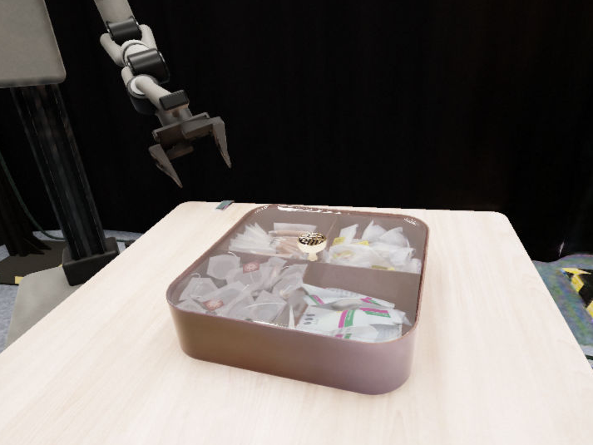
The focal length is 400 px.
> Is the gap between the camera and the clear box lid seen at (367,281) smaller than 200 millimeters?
no
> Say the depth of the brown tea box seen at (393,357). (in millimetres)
338 millimeters
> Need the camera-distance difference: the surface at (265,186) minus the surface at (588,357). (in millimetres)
724 millimeters
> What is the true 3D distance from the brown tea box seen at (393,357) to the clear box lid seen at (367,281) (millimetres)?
96 millimeters
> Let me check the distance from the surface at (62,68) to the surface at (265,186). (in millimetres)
950 millimeters
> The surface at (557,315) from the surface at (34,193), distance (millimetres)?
2319 millimeters
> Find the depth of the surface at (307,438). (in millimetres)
328 millimeters
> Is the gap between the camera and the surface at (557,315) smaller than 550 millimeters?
yes
